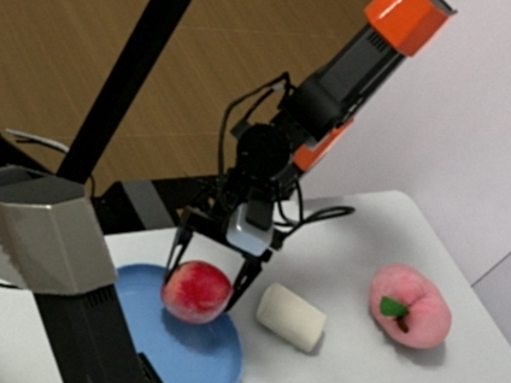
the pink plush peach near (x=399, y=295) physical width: 12.8 cm
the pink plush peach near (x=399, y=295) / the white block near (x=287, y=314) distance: 17.0 cm
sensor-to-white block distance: 112.6 cm
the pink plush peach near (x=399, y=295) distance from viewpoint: 119.1 cm
